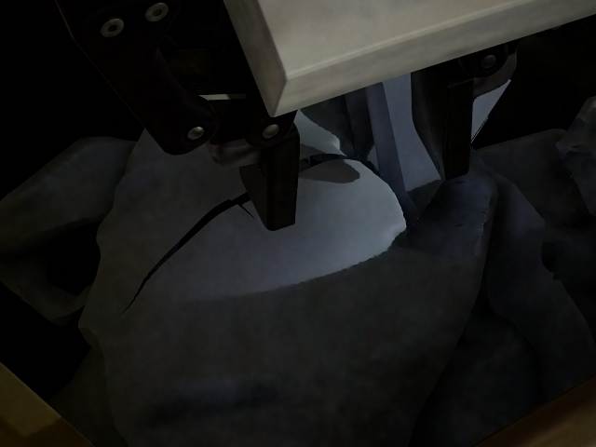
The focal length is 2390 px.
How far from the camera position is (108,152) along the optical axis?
674 mm

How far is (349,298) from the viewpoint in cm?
58.6

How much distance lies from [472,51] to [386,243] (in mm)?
196

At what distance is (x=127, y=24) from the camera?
0.49 m

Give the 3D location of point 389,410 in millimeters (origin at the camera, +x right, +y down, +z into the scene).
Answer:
(22, 45, 579)

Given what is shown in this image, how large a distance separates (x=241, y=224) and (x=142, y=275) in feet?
0.10

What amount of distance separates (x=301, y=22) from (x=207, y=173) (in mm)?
243

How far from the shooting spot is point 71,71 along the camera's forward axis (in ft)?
2.29

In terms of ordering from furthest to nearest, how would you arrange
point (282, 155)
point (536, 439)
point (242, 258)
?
1. point (242, 258)
2. point (282, 155)
3. point (536, 439)

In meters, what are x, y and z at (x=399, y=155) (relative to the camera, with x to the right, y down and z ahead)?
(0.026, -0.018, 0.627)

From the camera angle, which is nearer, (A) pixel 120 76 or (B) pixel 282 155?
(A) pixel 120 76

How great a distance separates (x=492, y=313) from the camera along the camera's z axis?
63.8 cm

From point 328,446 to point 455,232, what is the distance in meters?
0.10

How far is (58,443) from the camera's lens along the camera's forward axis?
539mm

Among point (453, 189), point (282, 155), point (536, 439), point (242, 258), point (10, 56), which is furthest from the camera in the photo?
point (10, 56)

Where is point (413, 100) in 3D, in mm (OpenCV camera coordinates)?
(28, -30, 588)

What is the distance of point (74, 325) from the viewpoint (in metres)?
0.67

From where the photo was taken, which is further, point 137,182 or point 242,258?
point 137,182

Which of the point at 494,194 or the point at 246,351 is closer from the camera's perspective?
the point at 246,351

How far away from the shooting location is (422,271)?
594 mm

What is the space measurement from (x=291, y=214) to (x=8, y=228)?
13.1 centimetres

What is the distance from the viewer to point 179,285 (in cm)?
59.8

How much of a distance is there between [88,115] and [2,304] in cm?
6.2
